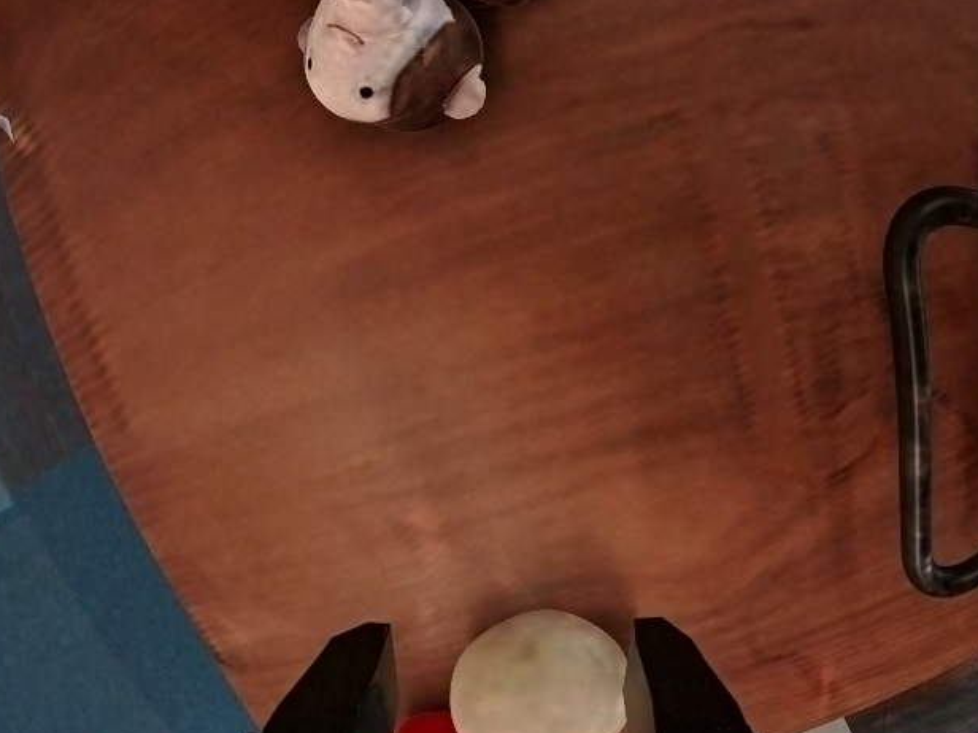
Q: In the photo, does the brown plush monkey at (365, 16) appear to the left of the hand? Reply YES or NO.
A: YES
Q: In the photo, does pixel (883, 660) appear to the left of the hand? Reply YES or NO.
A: NO
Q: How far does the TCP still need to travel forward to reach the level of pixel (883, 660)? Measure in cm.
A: around 4 centimeters
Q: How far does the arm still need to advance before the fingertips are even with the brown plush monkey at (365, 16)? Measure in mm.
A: around 6 millimeters
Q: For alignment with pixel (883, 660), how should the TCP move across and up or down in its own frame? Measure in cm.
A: 13 centimeters right and 5 centimeters down
